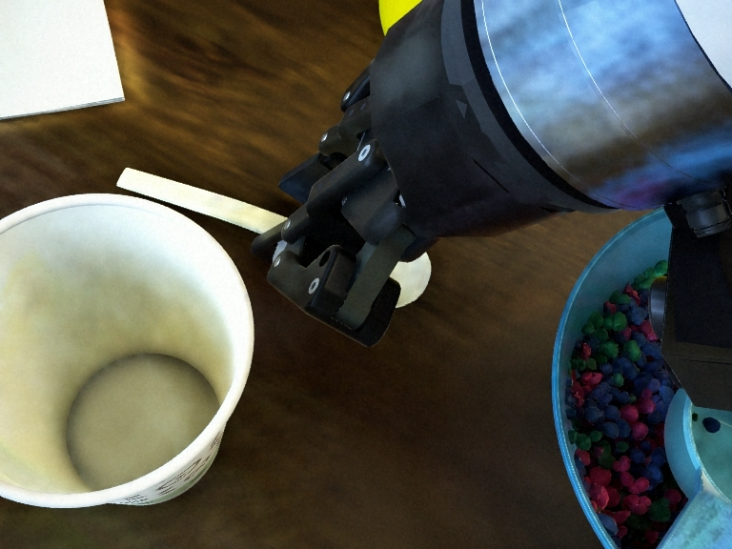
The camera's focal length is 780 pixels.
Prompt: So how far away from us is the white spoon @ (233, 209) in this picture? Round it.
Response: Close to 34 cm.

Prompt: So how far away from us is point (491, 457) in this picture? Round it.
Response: Close to 32 cm.

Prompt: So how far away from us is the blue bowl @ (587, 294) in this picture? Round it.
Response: Close to 29 cm.

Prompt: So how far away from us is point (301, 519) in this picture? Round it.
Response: Close to 30 cm.

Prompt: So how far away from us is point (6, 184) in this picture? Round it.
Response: Close to 35 cm.

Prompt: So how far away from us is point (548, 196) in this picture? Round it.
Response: Close to 19 cm.

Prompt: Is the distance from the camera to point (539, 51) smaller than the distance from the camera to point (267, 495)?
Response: yes

